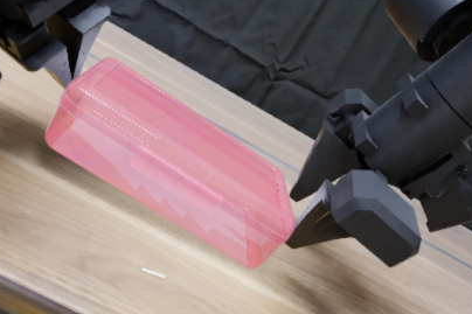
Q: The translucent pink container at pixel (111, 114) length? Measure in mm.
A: It comes to about 198mm.
